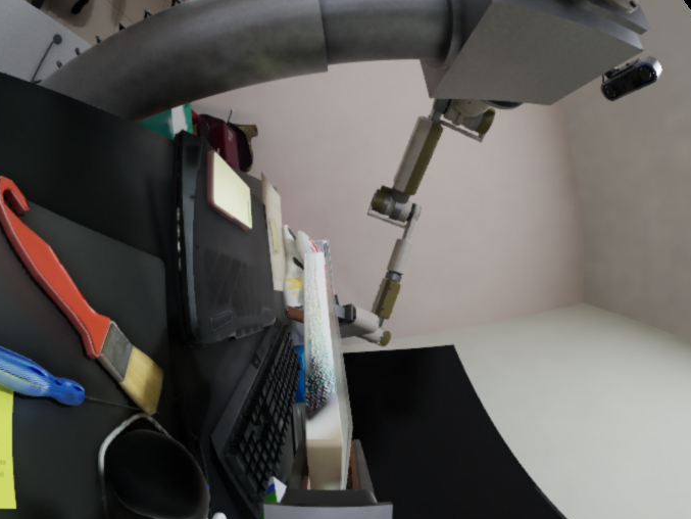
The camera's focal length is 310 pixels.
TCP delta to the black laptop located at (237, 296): left by 13.0 centimetres, then up by 5.9 centimetres, then forward by 27.1 centimetres
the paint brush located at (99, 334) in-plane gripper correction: left by 15.0 centimetres, then up by 6.2 centimetres
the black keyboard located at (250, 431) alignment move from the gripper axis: left by 10.4 centimetres, then down by 11.2 centimetres
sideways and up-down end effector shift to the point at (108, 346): left by 14.8 centimetres, then up by 5.3 centimetres
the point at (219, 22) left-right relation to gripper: left
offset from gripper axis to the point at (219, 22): left by 12.8 centimetres, then up by 39.0 centimetres
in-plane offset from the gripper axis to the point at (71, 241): left by 16.8 centimetres, then up by 12.3 centimetres
